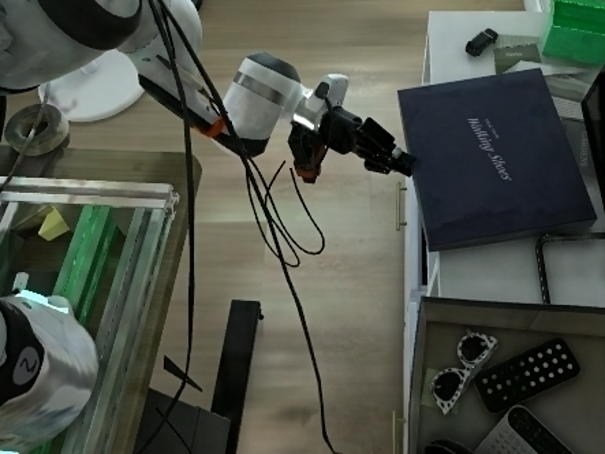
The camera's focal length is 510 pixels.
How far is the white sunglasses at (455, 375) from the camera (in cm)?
71.0
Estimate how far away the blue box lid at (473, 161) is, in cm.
86.2
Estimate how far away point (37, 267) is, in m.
0.688
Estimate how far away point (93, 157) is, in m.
0.769
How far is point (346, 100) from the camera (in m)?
1.703
